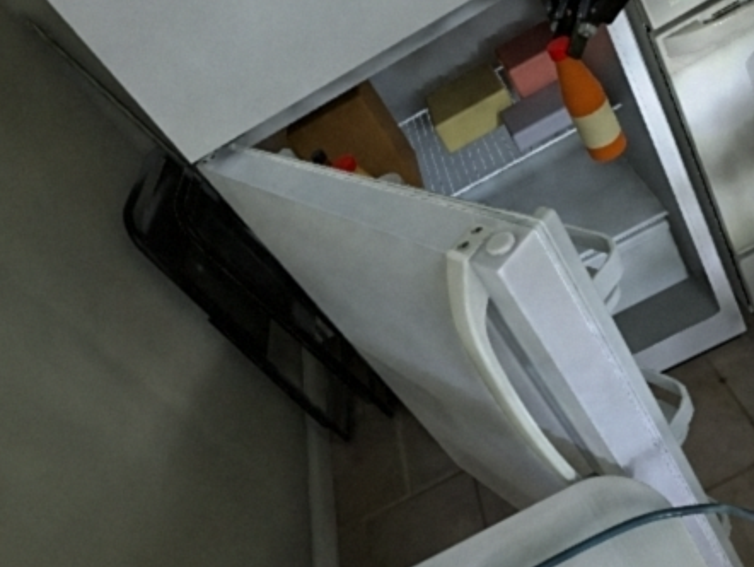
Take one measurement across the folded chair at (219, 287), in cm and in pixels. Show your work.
Physical span ~ 83.4 cm
Edges: (137, 176), (322, 426)
Span in pixels = sqrt((322 - 137)**2 + (426 - 176)**2) = 311 px
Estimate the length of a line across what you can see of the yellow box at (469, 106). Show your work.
Physical span ~ 17.8 cm
Edges: (433, 127), (504, 87)
Span in pixels = sqrt((504 - 433)**2 + (127 - 87)**2) = 81 px
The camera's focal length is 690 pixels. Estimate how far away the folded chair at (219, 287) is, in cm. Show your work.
Depth = focal length * physical span / span in pixels = 690 * 83.4 / 311 = 185.0 cm
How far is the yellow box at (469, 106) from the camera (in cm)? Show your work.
Depth = focal length * physical span / span in pixels = 690 * 17.8 / 81 = 151.6 cm
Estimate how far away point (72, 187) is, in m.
1.530
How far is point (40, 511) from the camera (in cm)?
100.5
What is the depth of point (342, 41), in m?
1.011
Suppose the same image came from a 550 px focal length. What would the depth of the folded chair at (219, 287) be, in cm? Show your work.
Depth = focal length * physical span / span in pixels = 550 * 83.4 / 311 = 147.5 cm
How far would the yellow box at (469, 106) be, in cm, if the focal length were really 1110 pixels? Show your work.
Depth = focal length * physical span / span in pixels = 1110 * 17.8 / 81 = 243.9 cm
